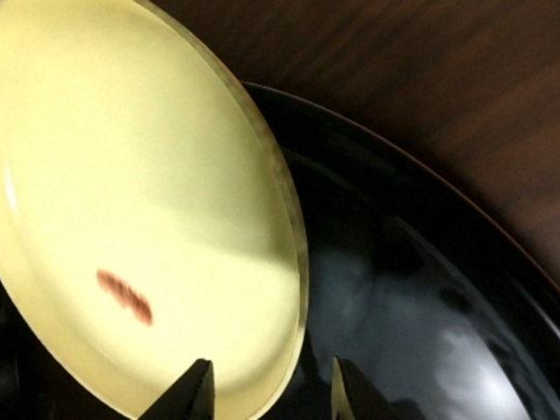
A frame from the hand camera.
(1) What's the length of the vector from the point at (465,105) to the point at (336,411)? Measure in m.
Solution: 0.091 m.
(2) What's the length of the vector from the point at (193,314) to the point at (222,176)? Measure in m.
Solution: 0.066 m.
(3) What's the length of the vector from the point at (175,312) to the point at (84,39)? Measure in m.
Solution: 0.117 m.
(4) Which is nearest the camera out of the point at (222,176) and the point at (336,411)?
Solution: The point at (336,411).
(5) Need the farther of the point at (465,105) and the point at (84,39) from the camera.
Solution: The point at (84,39).
